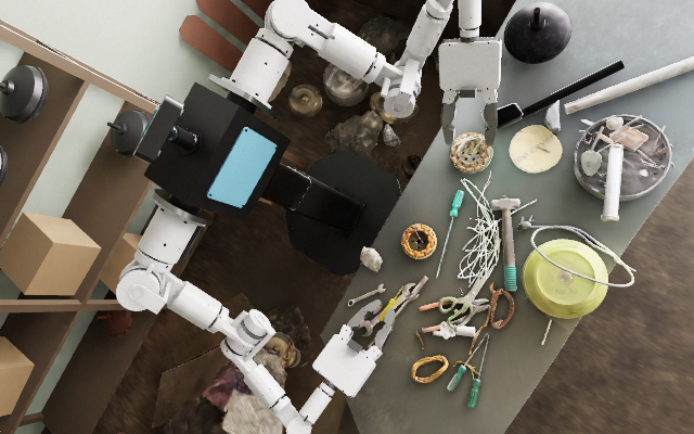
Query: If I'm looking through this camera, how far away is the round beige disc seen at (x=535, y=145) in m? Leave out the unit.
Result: 1.5
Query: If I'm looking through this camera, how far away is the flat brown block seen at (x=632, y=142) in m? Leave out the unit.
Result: 1.3
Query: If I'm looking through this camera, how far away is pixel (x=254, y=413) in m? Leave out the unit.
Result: 2.3
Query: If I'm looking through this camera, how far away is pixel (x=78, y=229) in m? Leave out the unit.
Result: 2.3
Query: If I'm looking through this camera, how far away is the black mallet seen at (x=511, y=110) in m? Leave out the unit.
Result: 1.5
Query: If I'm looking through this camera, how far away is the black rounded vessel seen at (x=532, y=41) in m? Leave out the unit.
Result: 1.4
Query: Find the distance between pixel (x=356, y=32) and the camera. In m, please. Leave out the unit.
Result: 2.7
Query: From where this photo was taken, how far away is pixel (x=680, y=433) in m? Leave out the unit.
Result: 1.9
